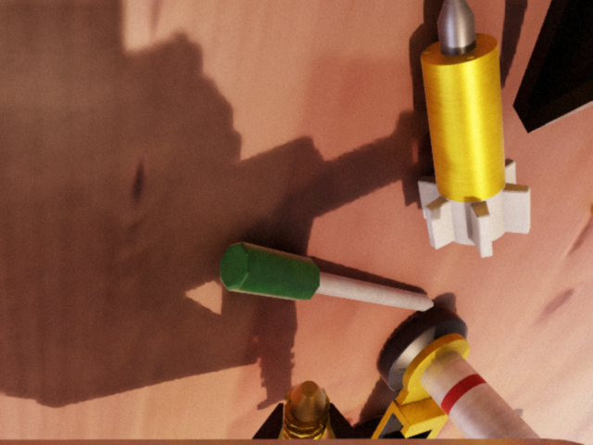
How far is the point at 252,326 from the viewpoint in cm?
16.5

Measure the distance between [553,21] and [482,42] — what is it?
19 millimetres

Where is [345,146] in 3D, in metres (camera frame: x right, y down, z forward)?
(0.014, -0.022, 0.140)

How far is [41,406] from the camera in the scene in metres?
0.139

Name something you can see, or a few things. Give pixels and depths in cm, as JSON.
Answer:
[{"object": "yellow cylinder", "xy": [479, 206], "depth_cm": 14.2}]

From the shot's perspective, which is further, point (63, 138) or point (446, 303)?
point (446, 303)

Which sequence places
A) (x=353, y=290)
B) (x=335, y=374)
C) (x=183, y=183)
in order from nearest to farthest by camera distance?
(x=183, y=183) < (x=353, y=290) < (x=335, y=374)

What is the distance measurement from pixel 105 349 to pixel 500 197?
12.5cm

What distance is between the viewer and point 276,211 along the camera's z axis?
0.464 feet

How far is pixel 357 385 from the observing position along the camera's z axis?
224mm

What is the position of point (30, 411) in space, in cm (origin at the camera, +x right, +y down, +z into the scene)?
(-7.6, 5.4, 13.8)

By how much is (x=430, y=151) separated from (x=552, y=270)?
0.144 metres

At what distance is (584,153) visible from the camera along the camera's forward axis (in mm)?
206

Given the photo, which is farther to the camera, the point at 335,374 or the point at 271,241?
the point at 335,374

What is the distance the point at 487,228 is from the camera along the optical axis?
0.141 metres

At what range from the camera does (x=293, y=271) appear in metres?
0.141

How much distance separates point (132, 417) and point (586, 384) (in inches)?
16.29

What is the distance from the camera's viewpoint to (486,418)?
0.187m
